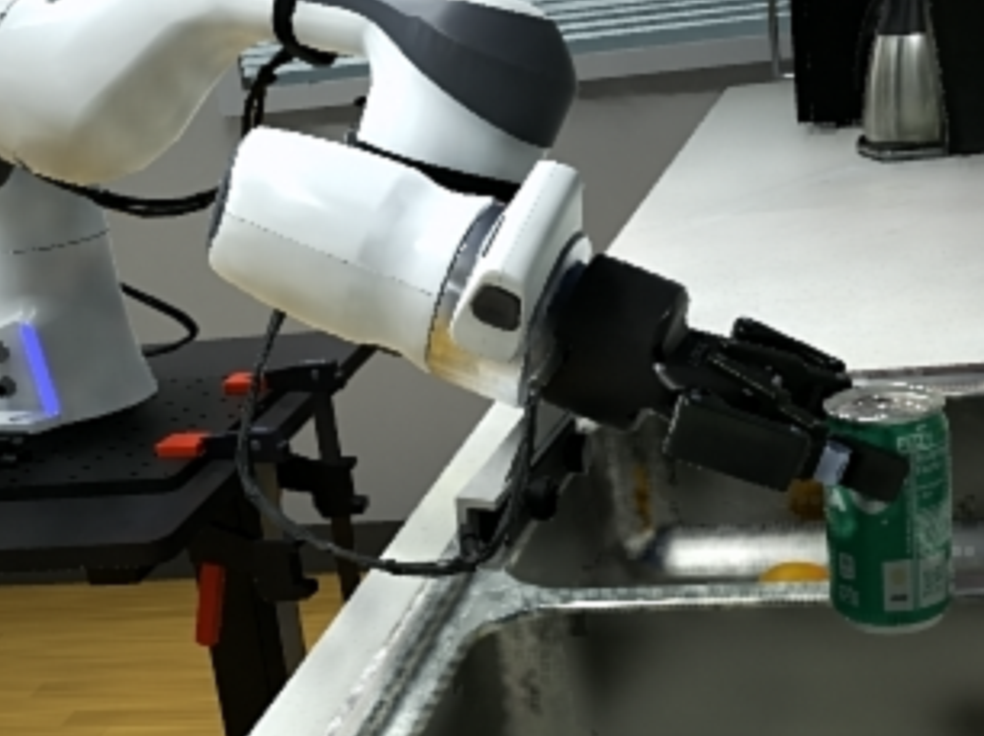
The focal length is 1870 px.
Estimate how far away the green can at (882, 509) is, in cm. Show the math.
Real span ≈ 5.6 cm
Edges: (826, 511), (951, 507)
Span in the image = √((951 − 826)² + (511 − 507)²) = 125 px
Depth = focal length × real span / span in the image = 1870 × 5.6 / 125 = 83.8 cm
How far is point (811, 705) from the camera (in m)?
1.01
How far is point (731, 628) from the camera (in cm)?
101.1
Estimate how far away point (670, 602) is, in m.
1.02
